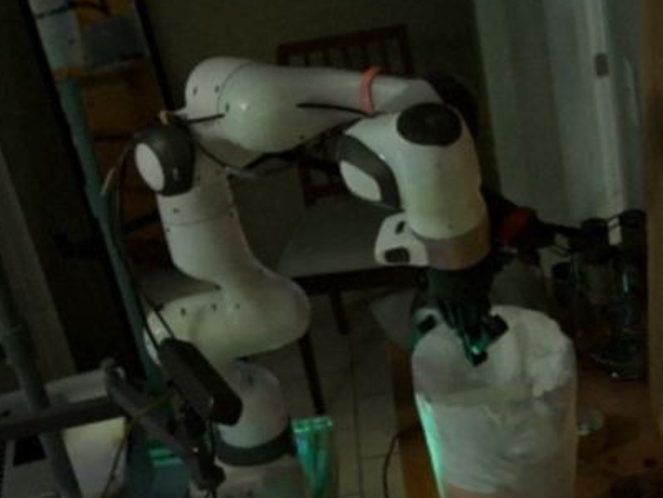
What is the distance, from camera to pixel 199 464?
1405 millimetres

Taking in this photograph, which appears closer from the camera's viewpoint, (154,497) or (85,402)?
(85,402)

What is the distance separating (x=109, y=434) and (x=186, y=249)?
0.414 meters

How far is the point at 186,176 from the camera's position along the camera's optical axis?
1.801 m

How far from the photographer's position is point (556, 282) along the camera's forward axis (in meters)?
2.373

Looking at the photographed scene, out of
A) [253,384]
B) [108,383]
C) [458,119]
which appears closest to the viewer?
[458,119]

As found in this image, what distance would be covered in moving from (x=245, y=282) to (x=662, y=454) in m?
0.665

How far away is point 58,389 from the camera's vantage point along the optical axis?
2.341m

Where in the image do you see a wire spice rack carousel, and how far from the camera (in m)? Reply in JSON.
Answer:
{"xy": [617, 354], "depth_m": 2.246}

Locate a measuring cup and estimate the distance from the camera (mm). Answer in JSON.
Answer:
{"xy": [643, 485], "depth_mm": 1921}

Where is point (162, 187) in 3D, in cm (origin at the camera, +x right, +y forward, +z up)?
(-22.8, 181.3, 8.3)

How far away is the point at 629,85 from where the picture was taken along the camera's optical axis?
2366mm

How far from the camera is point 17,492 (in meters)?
2.063

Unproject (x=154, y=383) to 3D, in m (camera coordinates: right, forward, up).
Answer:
(-0.314, 2.374, -0.238)

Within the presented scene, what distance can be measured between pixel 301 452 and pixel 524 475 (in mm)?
816

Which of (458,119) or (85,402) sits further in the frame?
(85,402)

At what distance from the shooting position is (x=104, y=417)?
1595 millimetres

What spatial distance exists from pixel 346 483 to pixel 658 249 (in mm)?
1803

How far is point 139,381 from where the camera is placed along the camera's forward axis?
2333 millimetres
